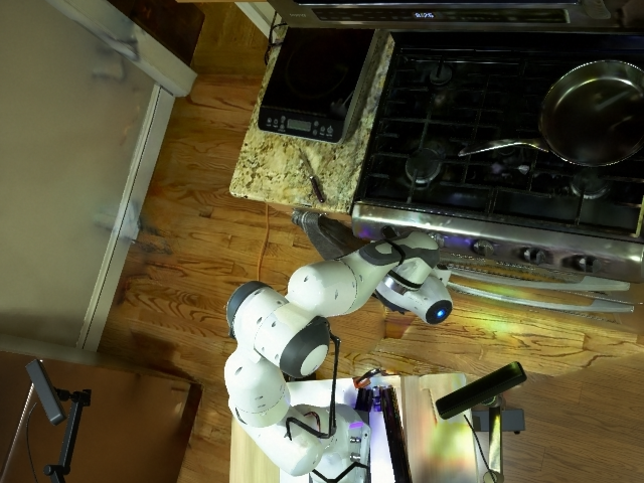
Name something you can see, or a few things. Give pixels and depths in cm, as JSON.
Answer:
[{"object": "stove", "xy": [483, 92], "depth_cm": 186.2}, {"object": "black induction cooktop", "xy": [317, 60], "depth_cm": 207.6}, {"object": "metal pan", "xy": [592, 108], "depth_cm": 172.9}]

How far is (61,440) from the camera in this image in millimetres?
2431

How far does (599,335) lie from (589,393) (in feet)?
0.67

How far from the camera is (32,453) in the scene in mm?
2329

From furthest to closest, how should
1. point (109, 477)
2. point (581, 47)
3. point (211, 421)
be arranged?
point (211, 421)
point (109, 477)
point (581, 47)

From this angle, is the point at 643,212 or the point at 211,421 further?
the point at 211,421

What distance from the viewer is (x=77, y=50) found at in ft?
10.34

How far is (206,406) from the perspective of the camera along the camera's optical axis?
3.10m

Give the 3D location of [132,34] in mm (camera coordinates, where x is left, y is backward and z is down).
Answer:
(865, -3256, -943)

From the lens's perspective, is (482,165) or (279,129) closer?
(482,165)

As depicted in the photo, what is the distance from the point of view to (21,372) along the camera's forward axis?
88.27 inches

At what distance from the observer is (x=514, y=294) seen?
228.5cm

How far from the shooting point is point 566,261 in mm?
1691

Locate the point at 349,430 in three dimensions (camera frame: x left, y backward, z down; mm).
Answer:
(-68, -1744, 461)

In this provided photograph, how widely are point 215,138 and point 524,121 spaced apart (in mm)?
1971

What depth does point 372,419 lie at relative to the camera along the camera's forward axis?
71.57 inches

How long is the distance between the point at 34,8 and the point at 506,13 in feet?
7.58

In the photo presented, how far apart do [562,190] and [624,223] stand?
165 mm
